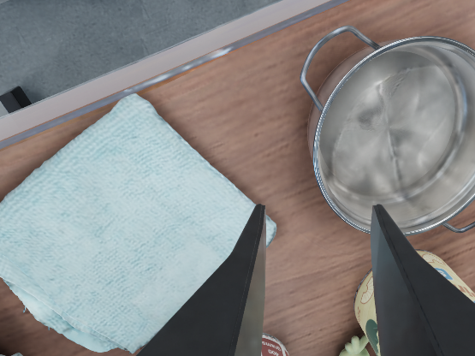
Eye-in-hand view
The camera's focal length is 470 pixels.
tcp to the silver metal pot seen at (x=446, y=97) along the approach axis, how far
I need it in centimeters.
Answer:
Approx. 11.7 centimeters
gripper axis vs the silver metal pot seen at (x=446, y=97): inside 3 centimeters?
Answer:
No
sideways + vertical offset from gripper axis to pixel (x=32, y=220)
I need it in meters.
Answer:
Left by 0.128 meters and down by 0.035 meters
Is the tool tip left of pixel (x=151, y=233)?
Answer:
No
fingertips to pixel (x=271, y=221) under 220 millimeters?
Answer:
Yes
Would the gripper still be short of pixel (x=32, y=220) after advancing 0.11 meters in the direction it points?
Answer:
No
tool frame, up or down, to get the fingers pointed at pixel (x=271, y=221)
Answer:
Down
